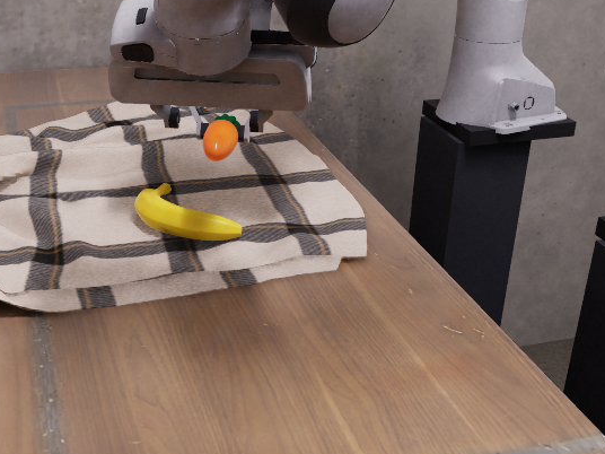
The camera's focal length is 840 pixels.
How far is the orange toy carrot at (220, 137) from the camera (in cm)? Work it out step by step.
Physical size ≈ 3.7 cm
Edge pixels: (206, 130), (235, 145)
Size in pixels = √((235 − 206)² + (145 − 130)²) = 33 px
Depth = focal length × physical size / size in pixels = 840 × 3.7 / 33 = 94.2 cm
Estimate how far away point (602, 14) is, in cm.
202.7
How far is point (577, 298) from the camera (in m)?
2.381
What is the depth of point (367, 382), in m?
0.798
